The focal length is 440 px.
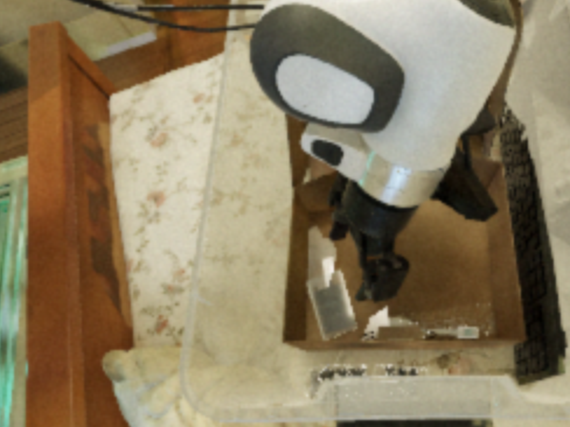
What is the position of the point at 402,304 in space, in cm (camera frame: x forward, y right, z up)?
(59.1, 18.1, -13.4)

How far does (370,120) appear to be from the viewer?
313 millimetres

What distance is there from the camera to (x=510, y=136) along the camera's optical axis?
0.611 m

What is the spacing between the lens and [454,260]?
0.597 m

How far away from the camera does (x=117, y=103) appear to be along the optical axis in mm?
978

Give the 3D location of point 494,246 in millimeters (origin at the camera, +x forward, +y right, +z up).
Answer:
(568, 306, -49)

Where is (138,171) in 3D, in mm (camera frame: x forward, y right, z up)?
(859, -233, 64)

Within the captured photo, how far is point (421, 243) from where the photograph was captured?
2.049 ft

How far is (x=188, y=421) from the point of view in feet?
1.667

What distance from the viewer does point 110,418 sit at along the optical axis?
61.8cm

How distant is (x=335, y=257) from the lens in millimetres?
657

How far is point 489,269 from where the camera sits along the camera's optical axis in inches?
22.64
